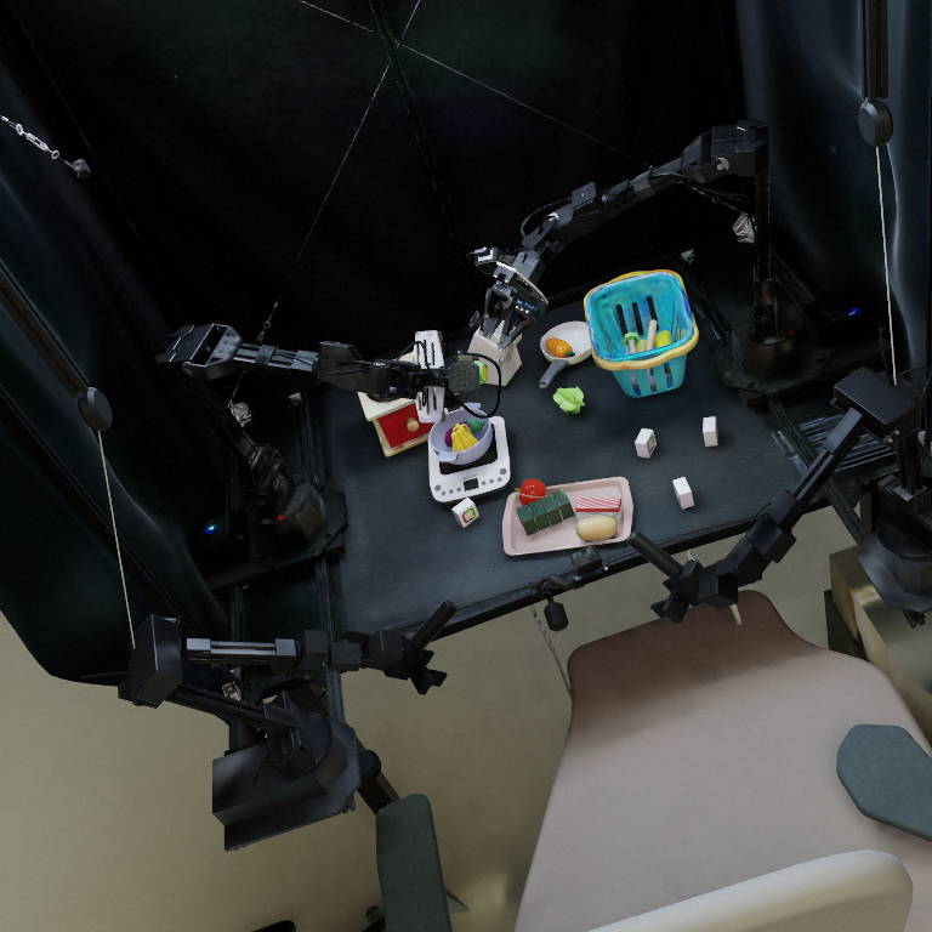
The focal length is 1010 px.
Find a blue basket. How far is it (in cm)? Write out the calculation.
Pixel: (664, 282)
Opposite edges: (591, 346), (695, 320)
Size in pixels = √((695 - 591)² + (346 - 320)²) = 107 px
Actual size ≈ 19.2 cm
Distance = focal length × actual size / size in pixels = 1010 × 19.2 / 107 = 181.2 cm
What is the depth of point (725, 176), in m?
2.081
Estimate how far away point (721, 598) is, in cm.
130.7
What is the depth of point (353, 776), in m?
1.479
